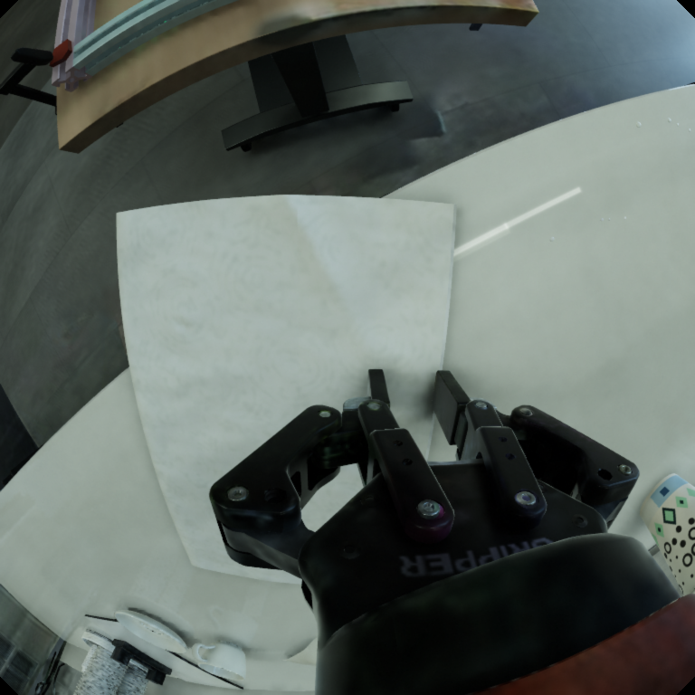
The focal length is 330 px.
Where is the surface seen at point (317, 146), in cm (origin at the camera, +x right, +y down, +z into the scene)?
(-9.3, -61.6, 87.9)

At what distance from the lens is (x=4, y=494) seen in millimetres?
251

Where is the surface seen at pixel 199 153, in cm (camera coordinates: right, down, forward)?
(-49.0, -64.2, 88.5)

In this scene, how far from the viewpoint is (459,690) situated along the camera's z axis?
0.021m

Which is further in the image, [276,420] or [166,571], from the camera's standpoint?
[166,571]

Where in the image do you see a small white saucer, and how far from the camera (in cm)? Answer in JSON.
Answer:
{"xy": [153, 635], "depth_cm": 31.2}

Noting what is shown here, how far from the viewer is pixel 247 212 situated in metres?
0.144

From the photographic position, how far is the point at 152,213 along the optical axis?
0.474 feet

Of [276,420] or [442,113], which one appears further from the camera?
[442,113]

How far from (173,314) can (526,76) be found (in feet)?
4.291

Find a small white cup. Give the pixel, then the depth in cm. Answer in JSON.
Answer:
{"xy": [228, 660], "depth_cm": 26.2}

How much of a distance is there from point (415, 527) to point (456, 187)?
0.144 meters

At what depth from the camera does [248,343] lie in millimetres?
164

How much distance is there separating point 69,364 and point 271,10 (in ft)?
5.195

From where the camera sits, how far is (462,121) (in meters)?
0.831

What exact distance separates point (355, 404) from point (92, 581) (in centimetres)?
50.5

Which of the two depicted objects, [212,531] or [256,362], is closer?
[256,362]

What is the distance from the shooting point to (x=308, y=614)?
0.824ft

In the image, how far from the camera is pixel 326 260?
0.486 feet
